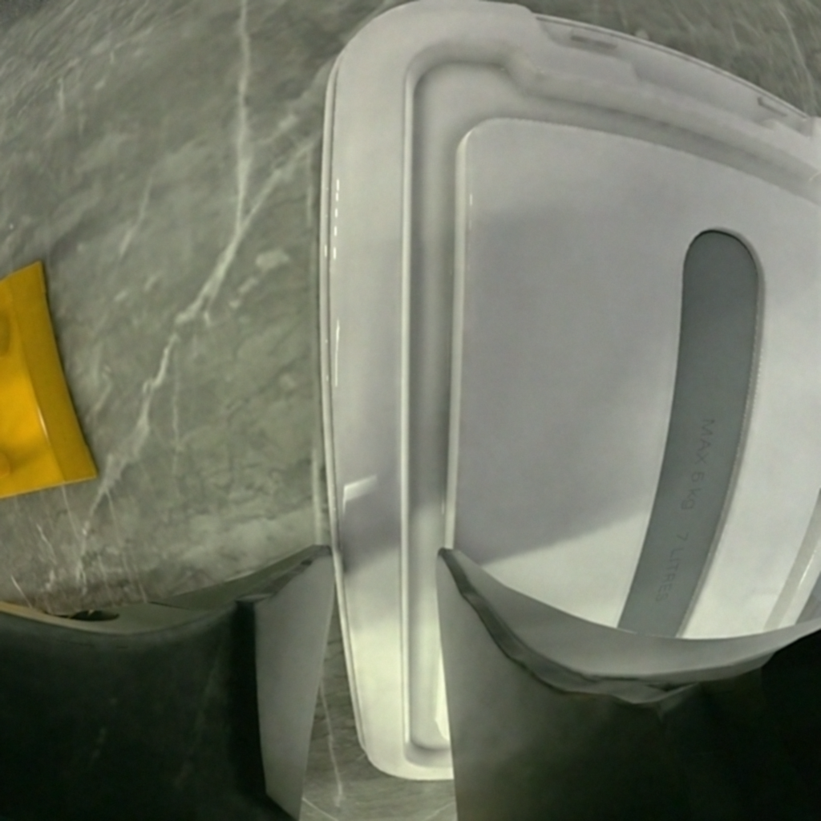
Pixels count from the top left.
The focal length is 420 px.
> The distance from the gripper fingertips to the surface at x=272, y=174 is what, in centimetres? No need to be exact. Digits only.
10
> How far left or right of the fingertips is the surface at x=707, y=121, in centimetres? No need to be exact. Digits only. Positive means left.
-9
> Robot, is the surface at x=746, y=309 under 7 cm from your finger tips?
No.
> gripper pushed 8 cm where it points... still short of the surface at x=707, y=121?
No.
